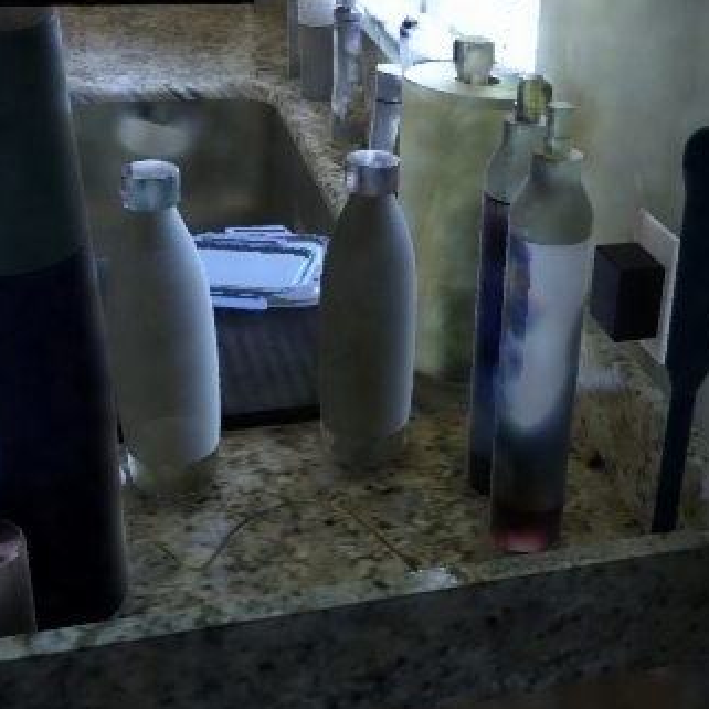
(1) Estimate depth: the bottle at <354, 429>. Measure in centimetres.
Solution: 102.0 centimetres
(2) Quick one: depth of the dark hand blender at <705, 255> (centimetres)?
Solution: 73.8 centimetres
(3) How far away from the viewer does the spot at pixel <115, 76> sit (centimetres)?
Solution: 214.4 centimetres
